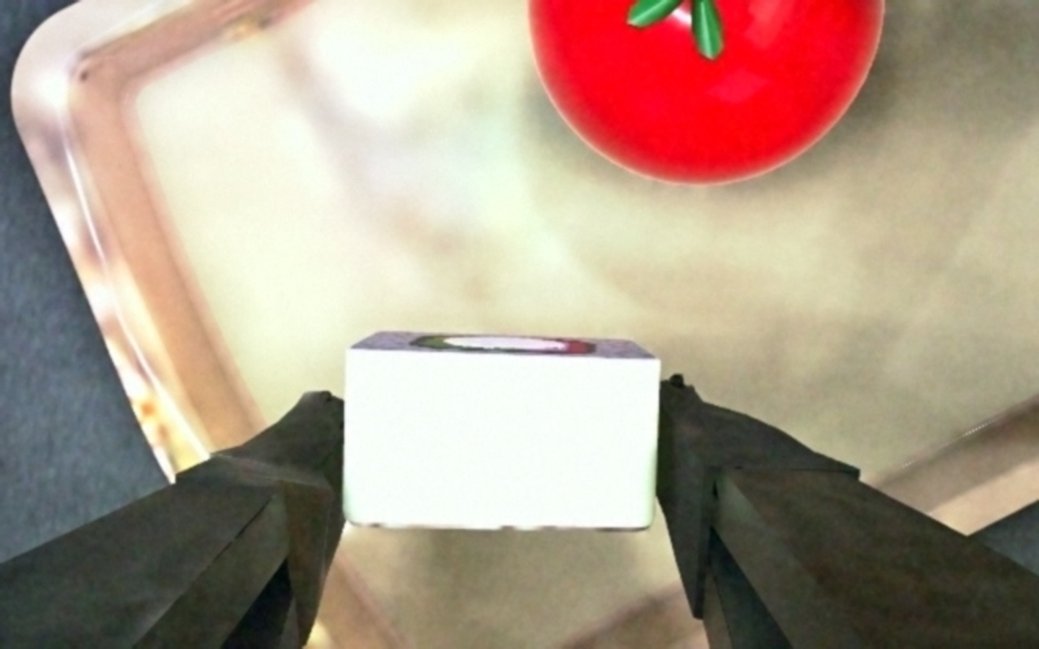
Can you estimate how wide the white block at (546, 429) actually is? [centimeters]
3.6 cm.

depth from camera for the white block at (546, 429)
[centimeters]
13.7 cm.

